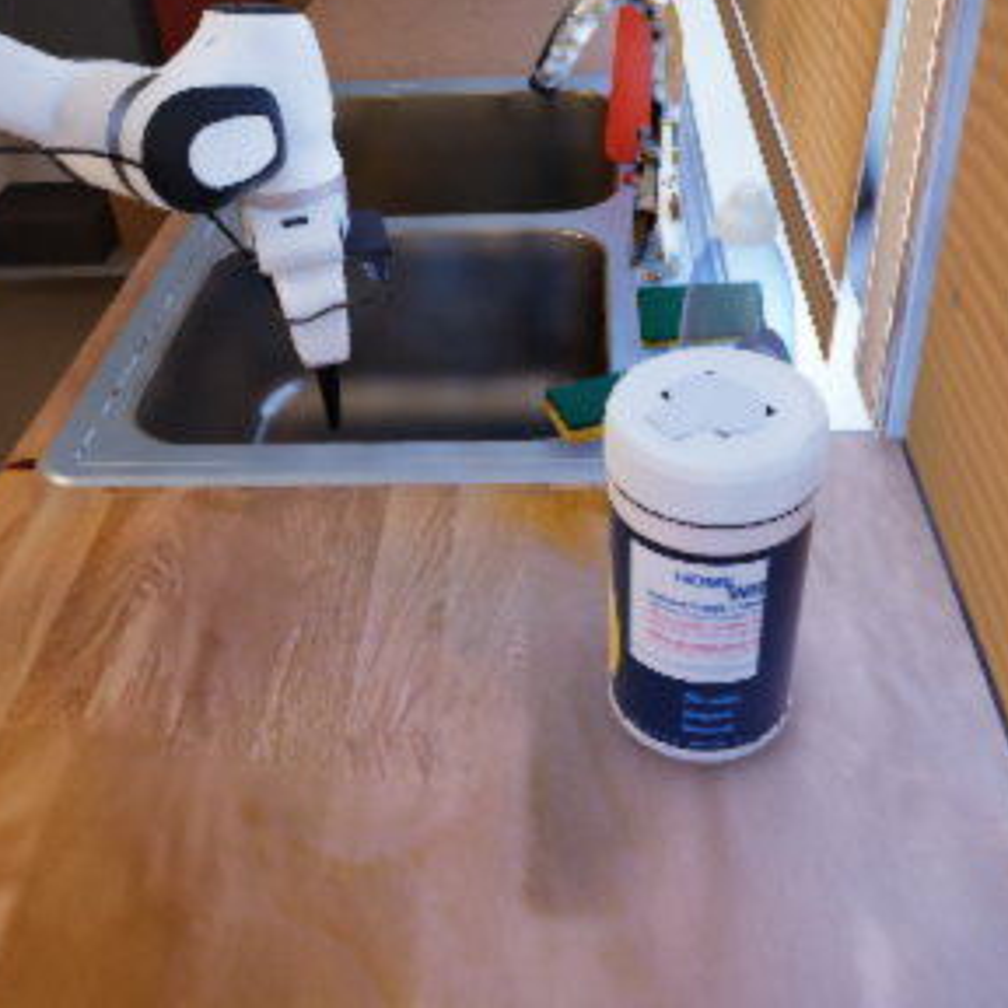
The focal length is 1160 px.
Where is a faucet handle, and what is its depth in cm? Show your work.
Position in the image: (663, 194)
Endpoints: (656, 165), (656, 283)
Apparent size = 283 - 165 = 118 px
Actual size ≈ 10.7 cm
Depth = focal length × actual size / apparent size = 1160 × 10.7 / 118 = 105.2 cm
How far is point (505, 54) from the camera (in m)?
1.609
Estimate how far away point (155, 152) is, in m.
0.787
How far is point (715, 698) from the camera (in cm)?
59.8
